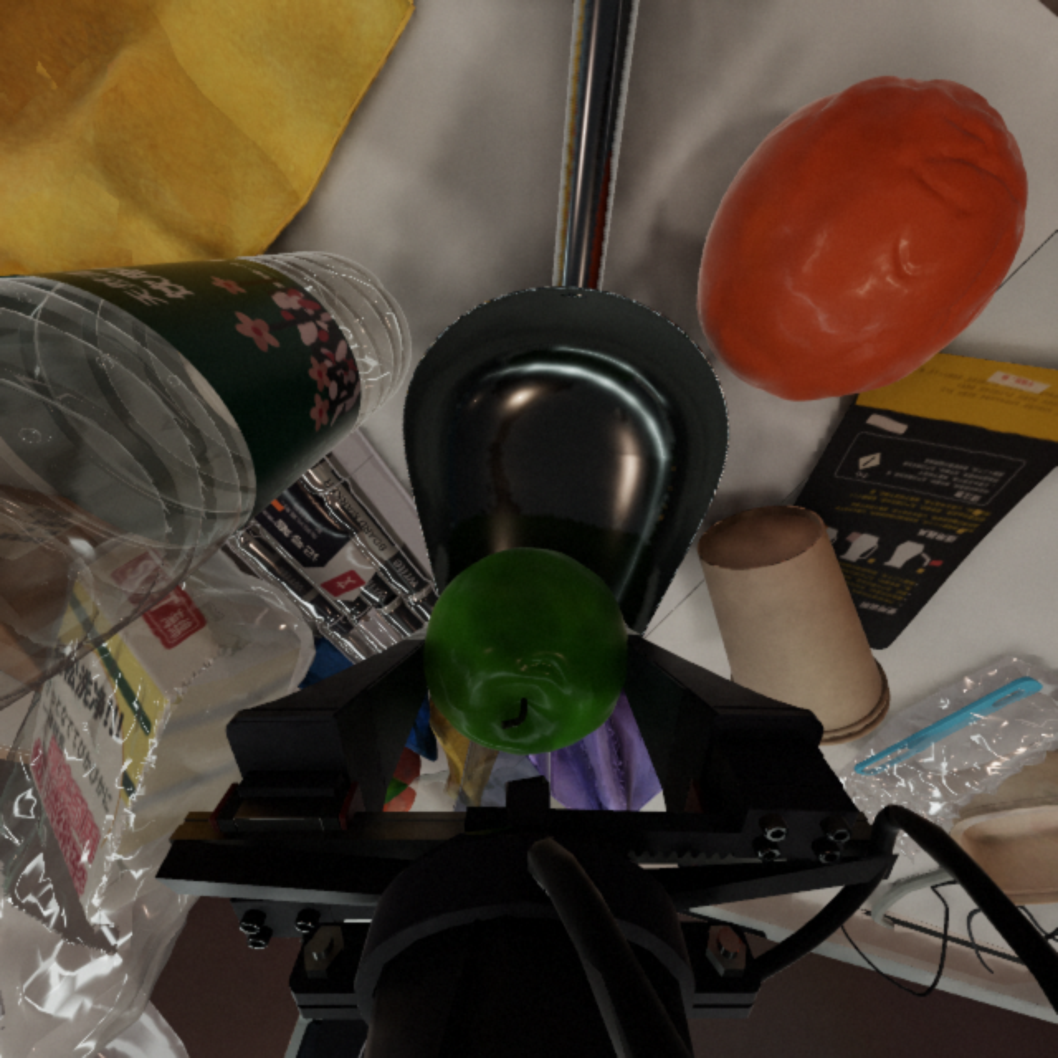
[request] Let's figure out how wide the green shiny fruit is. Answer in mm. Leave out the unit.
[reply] 75
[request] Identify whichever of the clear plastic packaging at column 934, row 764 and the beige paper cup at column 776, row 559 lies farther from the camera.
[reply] clear plastic packaging
